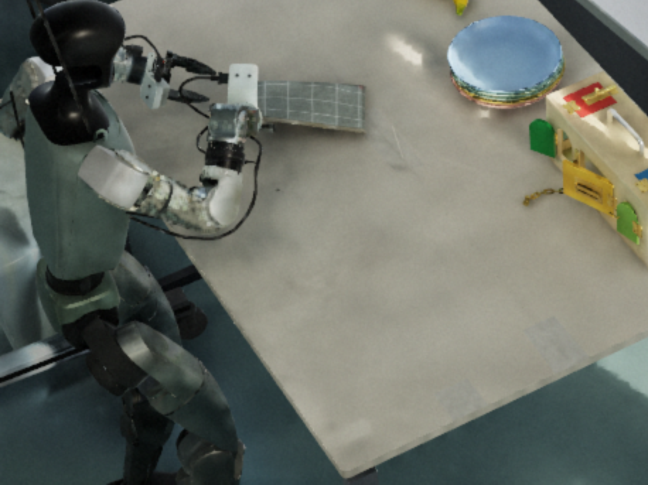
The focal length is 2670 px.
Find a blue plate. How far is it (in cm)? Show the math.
Pixel: (538, 51)
Edges: (447, 54), (561, 54)
Apparent size = 561 - 447 = 114 px
Real size ≈ 19.4 cm
Distance = focal length · real size / apparent size = 2670 · 19.4 / 114 = 454.4 cm
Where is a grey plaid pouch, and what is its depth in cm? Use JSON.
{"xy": [320, 99], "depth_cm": 450.4}
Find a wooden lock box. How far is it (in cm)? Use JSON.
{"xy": [616, 170], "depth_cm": 417.5}
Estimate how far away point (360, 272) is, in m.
4.248
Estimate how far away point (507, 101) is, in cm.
448.6
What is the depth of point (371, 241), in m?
4.297
